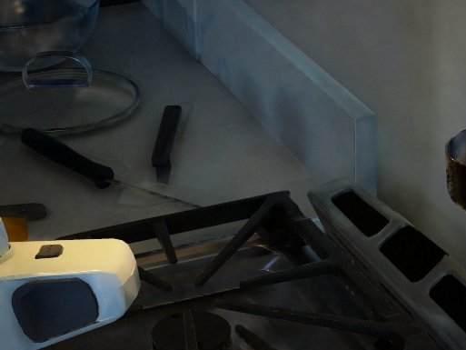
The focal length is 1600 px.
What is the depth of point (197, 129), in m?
1.690
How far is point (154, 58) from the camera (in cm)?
187.8
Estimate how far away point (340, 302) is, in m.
1.347
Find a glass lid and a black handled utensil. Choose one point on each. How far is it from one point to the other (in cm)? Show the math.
Glass lid: at (61, 93), depth ≈ 172.2 cm
Black handled utensil: at (105, 177), depth ≈ 155.7 cm
Difference in the image plane ≈ 11.3 cm
Depth difference = 172.2 - 155.7 = 16.5 cm
Total distance = √(difference in the image plane² + depth difference²) = √(11.3² + 16.5²) = 20.0 cm
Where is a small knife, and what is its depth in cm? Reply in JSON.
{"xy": [168, 121], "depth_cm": 167.5}
